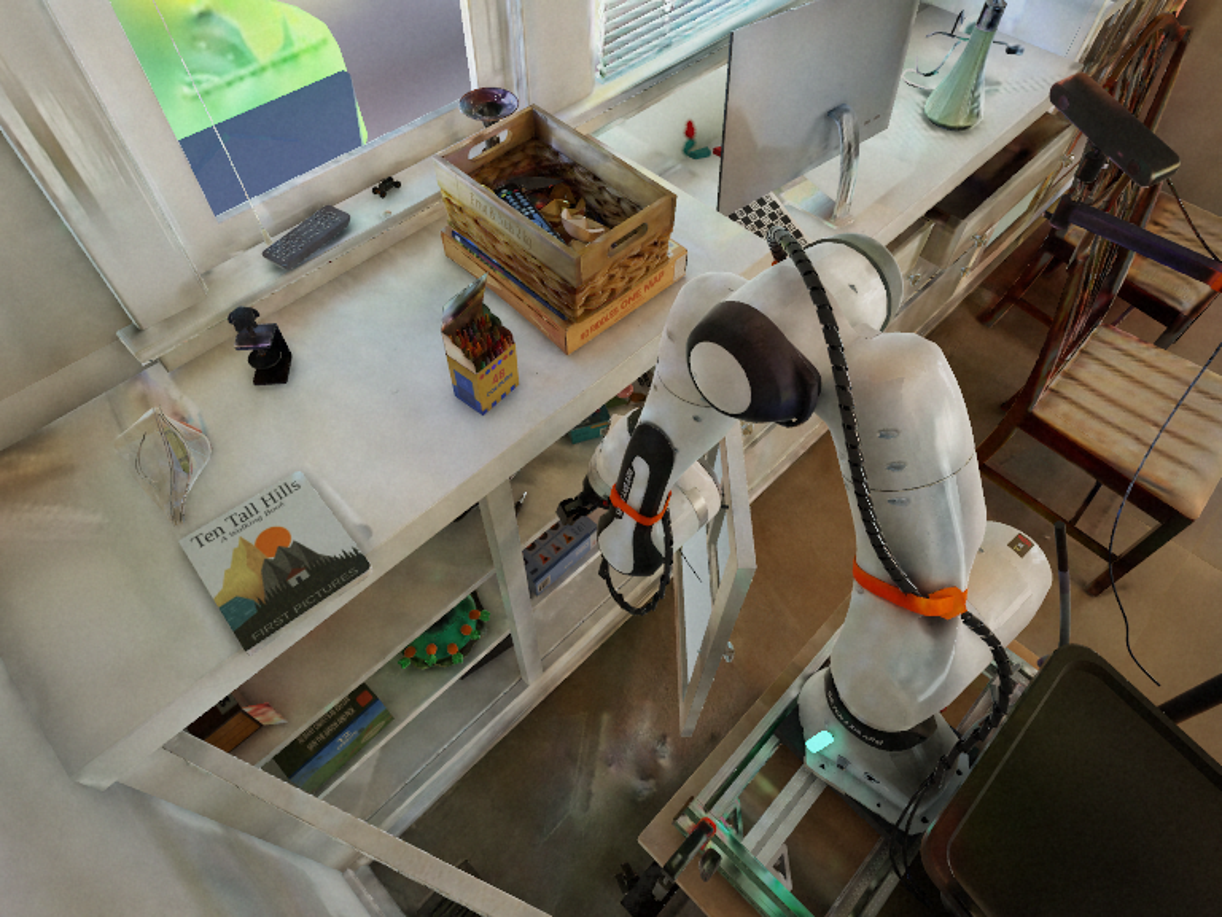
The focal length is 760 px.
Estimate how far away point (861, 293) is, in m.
0.640
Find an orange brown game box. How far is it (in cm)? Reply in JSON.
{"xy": [597, 328], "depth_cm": 111.7}
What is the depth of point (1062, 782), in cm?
82.3
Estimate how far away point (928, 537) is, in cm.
63.3
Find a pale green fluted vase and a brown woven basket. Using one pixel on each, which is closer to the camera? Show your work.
Pale green fluted vase: at (963, 113), depth ≈ 177.2 cm
Brown woven basket: at (473, 214), depth ≈ 108.7 cm
Compare the depths: 108.7 < 177.2
Closer: brown woven basket
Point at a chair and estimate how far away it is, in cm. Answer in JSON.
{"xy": [1130, 395], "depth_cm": 190.1}
